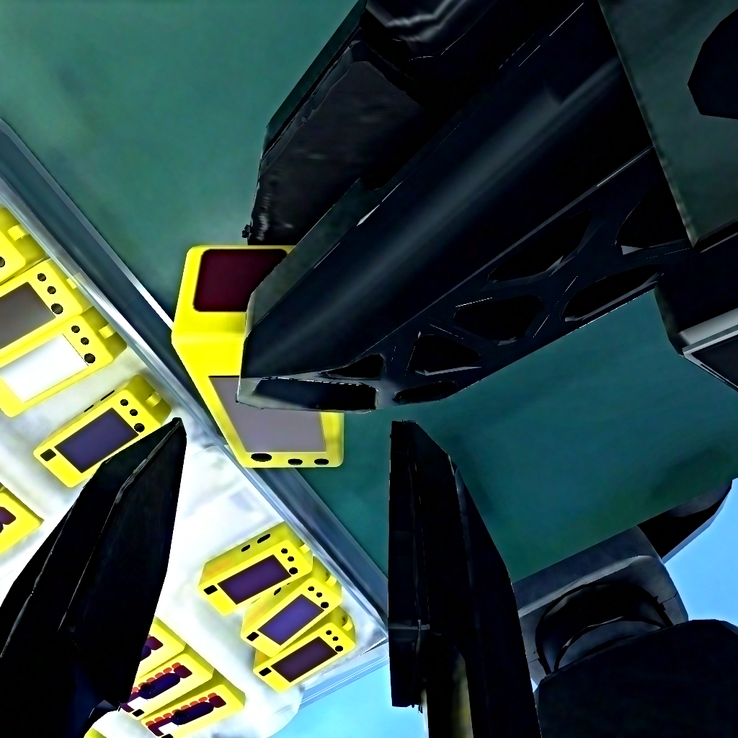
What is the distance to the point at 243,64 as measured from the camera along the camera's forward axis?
23.2 centimetres

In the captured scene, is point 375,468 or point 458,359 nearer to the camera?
point 458,359

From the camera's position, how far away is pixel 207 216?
254mm

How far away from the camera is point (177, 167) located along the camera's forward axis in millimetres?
245

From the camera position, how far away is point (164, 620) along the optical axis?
12.36 inches

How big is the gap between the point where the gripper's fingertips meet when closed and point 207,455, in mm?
189

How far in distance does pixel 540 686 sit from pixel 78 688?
1.082 feet

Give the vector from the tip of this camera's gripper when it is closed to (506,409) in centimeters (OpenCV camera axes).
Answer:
(9.2, 0.9, 17.8)

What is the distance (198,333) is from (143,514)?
0.037 meters

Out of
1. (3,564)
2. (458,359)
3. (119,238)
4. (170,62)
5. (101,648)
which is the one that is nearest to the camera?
(458,359)

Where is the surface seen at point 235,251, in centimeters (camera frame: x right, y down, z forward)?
(-2.3, -2.0, 9.5)

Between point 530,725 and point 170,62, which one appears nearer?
point 530,725

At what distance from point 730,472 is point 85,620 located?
35.6 centimetres

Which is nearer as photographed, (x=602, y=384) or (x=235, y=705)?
(x=602, y=384)

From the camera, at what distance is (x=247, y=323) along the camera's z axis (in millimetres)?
71

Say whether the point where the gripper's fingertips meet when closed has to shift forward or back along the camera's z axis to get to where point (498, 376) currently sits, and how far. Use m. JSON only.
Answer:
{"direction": "forward", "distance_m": 0.170}

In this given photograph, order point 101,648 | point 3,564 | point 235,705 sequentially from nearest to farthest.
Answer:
point 101,648 < point 3,564 < point 235,705

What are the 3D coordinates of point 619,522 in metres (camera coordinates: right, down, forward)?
(0.152, 0.093, 0.337)

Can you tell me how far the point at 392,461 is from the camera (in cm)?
10.2

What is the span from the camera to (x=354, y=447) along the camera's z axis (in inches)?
12.02

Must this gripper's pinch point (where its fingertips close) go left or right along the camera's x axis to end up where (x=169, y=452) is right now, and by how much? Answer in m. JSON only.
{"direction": "left", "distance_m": 0.023}

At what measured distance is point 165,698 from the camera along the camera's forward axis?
1.103 ft

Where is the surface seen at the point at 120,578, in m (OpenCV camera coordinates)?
(-0.040, 0.034, 0.090)

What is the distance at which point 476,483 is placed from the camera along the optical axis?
1.048 feet

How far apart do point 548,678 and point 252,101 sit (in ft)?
1.184

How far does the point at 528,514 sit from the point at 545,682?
0.343 feet

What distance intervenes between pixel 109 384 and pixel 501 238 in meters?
0.274
